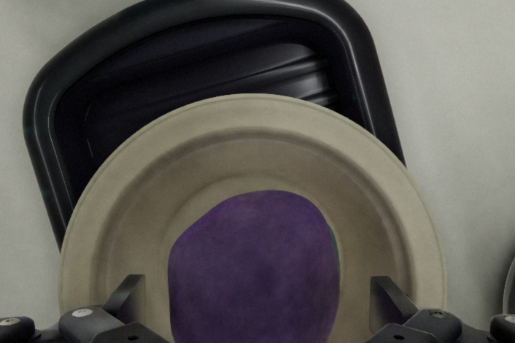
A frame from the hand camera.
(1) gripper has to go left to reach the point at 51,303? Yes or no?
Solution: yes
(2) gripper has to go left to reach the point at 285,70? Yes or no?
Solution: no
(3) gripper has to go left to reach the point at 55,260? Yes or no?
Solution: yes
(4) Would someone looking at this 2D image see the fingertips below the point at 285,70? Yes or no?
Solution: yes
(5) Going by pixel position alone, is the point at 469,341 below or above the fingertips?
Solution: below
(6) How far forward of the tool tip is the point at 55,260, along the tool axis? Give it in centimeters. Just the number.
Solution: 3.3
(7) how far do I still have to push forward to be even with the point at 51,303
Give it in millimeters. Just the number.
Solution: 33
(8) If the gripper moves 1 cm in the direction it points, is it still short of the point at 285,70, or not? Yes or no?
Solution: yes
